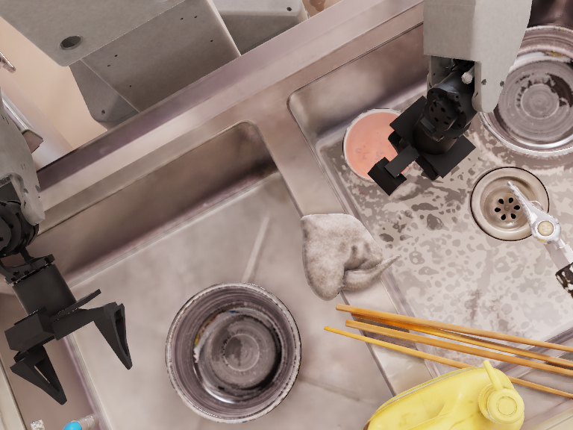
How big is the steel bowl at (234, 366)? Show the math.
Actual size ≈ 20.4 cm
Opposite edges: (232, 281), (232, 423)
Size in the image = 423 − 281 = 142 px
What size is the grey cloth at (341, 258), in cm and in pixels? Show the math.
Actual size ≈ 11.9 cm
Opposite edges: (301, 218), (368, 285)
Size in the image = √((368 − 301)² + (285 − 218)²) = 95 px
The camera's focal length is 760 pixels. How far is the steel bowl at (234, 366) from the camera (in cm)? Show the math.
Depth = focal length × actual size ÷ size in the image = 760 × 20.4 ÷ 142 = 109.2 cm
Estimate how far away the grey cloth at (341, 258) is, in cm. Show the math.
Depth = focal length × actual size ÷ size in the image = 760 × 11.9 ÷ 95 = 95.2 cm
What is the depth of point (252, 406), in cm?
113.3
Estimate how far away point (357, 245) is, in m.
0.928
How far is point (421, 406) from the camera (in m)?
0.732
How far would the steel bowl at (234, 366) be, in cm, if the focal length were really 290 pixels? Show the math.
Depth = focal length × actual size ÷ size in the image = 290 × 20.4 ÷ 142 = 41.7 cm
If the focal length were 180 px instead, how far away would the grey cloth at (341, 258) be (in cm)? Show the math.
Depth = focal length × actual size ÷ size in the image = 180 × 11.9 ÷ 95 = 22.5 cm
